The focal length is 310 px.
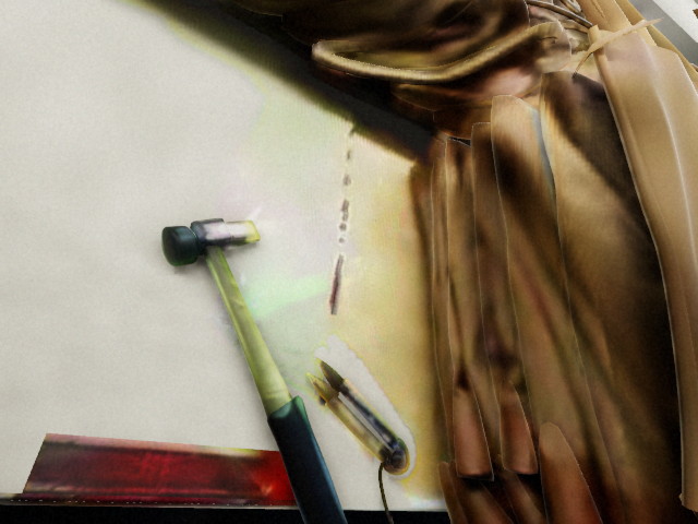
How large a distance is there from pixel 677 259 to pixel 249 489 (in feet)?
1.002

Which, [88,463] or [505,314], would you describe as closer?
[88,463]

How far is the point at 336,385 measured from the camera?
26.5 centimetres

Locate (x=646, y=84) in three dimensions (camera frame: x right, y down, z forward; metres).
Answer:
(0.209, -0.124, 0.220)

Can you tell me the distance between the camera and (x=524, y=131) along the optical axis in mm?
273

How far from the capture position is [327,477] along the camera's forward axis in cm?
22.5

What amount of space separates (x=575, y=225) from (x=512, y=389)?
12.7cm

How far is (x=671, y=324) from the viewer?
6.73 inches

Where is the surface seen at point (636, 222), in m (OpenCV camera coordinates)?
(0.199, -0.028, 0.216)

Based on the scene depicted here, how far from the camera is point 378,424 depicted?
10.49 inches

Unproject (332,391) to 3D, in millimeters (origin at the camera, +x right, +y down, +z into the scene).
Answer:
(-14, 108, 260)

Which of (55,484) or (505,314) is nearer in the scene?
(55,484)

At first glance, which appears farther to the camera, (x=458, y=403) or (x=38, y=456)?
(x=458, y=403)

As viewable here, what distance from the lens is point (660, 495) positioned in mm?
169

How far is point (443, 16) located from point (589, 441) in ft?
1.379

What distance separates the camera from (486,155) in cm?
31.2

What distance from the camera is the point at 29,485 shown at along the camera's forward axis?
0.580 ft

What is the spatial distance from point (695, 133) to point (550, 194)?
0.297 feet

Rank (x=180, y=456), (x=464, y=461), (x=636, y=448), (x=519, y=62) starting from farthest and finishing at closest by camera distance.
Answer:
(x=519, y=62) → (x=464, y=461) → (x=180, y=456) → (x=636, y=448)

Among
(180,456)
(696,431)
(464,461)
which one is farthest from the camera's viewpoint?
(464,461)

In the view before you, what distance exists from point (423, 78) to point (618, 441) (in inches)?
15.48

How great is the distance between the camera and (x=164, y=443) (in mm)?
207
